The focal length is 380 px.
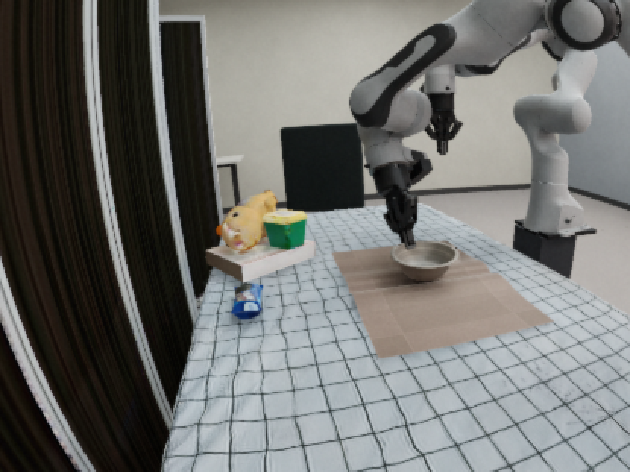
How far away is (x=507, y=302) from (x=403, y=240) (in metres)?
0.251

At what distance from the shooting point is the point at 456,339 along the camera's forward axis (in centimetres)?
51.1

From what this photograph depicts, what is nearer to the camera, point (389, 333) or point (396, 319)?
point (389, 333)

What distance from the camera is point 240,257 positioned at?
815 millimetres

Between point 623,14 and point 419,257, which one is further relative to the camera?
point 419,257

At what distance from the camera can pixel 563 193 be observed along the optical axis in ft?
2.912

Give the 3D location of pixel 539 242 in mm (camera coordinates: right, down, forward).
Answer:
(617, 13, 914)

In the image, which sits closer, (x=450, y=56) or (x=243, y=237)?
(x=450, y=56)

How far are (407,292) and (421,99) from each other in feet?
1.234

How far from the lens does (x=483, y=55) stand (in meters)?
0.546

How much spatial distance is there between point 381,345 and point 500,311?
220mm

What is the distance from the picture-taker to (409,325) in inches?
22.14

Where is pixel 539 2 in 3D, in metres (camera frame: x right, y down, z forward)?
(0.356, -0.377, 0.449)

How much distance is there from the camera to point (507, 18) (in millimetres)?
482

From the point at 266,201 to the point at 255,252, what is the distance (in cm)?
12.8

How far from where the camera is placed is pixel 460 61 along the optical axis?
0.564 m

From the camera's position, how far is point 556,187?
0.882 m
